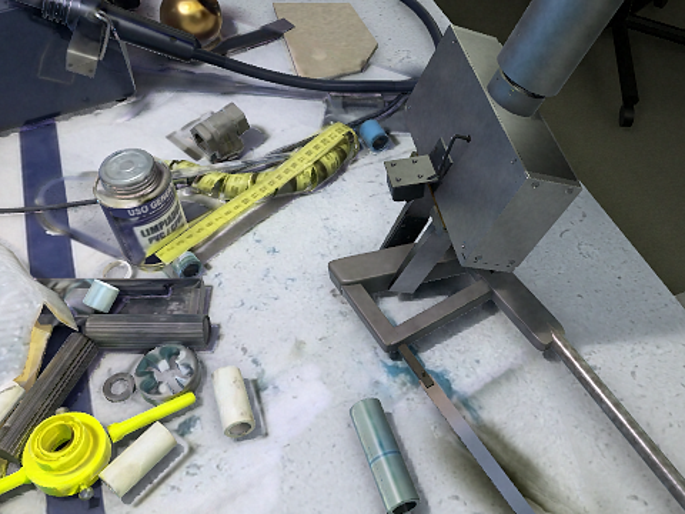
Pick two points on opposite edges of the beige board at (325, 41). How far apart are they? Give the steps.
Physical span ≈ 10.7 cm
Edges: (285, 41), (376, 41)
Apparent span = 376 - 285 = 91 px
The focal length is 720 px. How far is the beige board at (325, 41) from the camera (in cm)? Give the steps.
Depth = focal length * physical span / apparent span = 720 * 10.7 / 91 = 84.7 cm
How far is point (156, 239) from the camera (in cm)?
61.6
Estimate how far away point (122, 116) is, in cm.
78.0
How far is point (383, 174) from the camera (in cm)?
70.3
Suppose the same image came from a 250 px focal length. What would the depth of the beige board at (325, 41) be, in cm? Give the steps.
Depth = focal length * physical span / apparent span = 250 * 10.7 / 91 = 29.4 cm
